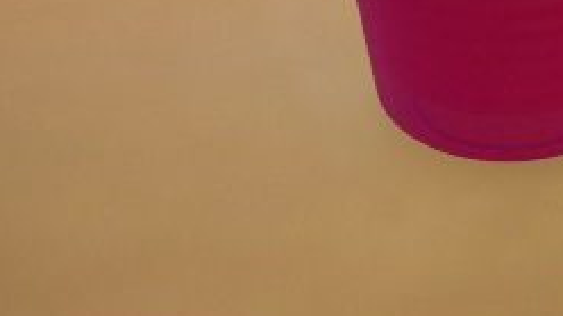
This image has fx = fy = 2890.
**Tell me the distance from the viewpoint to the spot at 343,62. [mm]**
582 mm.

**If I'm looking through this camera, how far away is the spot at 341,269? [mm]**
525 mm.

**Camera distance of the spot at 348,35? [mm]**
591 mm.

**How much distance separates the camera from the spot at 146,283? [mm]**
525 mm.

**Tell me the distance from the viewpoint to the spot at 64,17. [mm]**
603 mm.

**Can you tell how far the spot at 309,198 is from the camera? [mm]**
544 mm.

